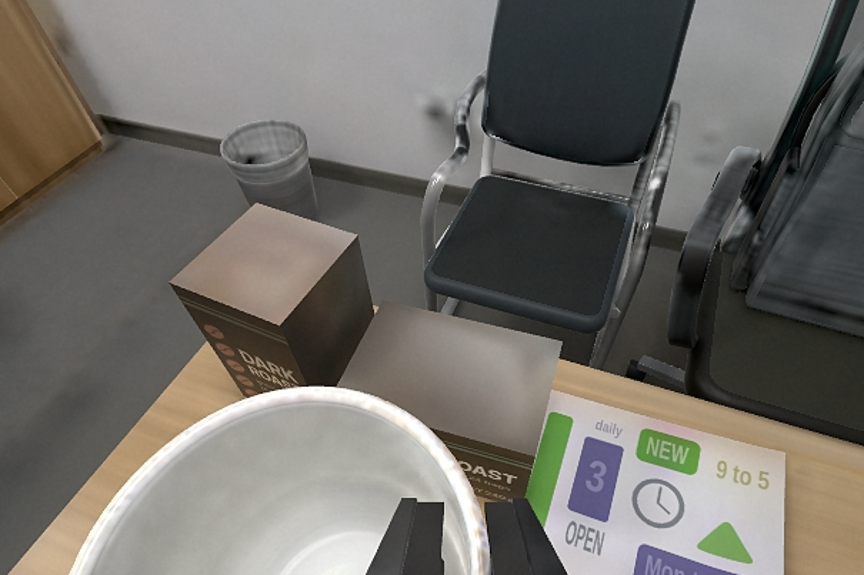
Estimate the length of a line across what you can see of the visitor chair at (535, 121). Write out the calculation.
True size ≈ 49.7 cm
Edges: (460, 96), (669, 166)
Size in the image = √((669 − 460)² + (166 − 96)²) = 220 px
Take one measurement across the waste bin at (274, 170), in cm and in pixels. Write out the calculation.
True size ≈ 23.4 cm
Edges: (235, 178), (309, 165)
Size in the image = √((309 − 235)² + (178 − 165)²) = 75 px
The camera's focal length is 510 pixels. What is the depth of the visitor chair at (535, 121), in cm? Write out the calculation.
Distance from the camera = focal length × true size / size in the image = 510 × 49.7 / 220 = 115.2 cm
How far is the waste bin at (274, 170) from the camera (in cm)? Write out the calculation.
Distance from the camera = focal length × true size / size in the image = 510 × 23.4 / 75 = 159.1 cm
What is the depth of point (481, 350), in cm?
38.4
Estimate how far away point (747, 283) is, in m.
0.974
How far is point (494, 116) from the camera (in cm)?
120.6
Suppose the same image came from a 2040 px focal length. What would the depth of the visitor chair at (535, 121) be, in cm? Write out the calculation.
Distance from the camera = focal length × true size / size in the image = 2040 × 49.7 / 220 = 460.9 cm
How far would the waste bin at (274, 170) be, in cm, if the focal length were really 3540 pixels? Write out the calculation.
Distance from the camera = focal length × true size / size in the image = 3540 × 23.4 / 75 = 1104.5 cm
